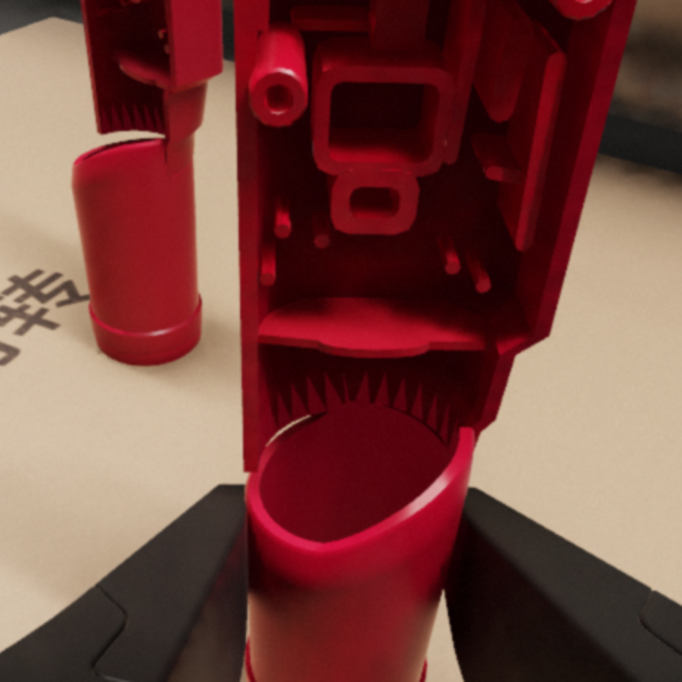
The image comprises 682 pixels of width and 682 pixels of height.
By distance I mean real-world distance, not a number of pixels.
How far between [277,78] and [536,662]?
5.6cm

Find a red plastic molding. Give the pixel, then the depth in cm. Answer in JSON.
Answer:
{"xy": [156, 68], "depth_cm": 16.9}

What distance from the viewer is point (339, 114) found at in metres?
0.083

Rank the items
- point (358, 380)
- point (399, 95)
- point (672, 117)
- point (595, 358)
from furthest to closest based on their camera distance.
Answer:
1. point (672, 117)
2. point (595, 358)
3. point (358, 380)
4. point (399, 95)

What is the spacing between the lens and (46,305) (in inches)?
8.37

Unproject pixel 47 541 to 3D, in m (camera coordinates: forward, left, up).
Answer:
(0.153, 0.056, -0.038)

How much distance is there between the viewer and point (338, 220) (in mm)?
81

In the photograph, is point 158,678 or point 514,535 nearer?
point 158,678

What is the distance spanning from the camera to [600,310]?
22.9 centimetres

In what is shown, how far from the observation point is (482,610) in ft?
0.294

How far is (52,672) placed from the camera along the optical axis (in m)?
0.057

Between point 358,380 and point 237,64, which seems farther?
point 358,380

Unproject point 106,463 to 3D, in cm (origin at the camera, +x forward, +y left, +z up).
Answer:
(17.0, 4.9, -2.6)

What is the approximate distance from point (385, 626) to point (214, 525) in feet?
0.078

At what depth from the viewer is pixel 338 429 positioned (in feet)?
0.354

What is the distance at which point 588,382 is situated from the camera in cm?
20.4

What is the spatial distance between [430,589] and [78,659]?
4.8 cm

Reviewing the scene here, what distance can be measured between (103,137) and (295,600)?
23.6 centimetres
